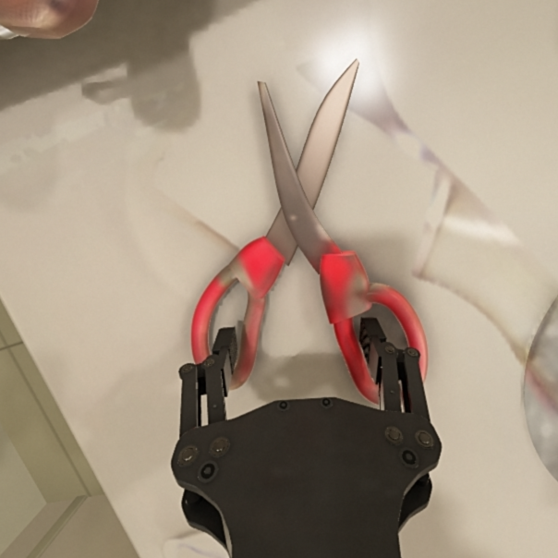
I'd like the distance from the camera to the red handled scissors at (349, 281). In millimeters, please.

159mm

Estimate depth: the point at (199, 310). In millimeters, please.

190mm

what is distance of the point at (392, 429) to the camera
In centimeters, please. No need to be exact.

11cm

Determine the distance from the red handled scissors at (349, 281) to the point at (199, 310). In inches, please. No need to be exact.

4in

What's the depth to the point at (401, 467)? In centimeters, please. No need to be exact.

10cm

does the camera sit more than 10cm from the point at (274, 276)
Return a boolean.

true

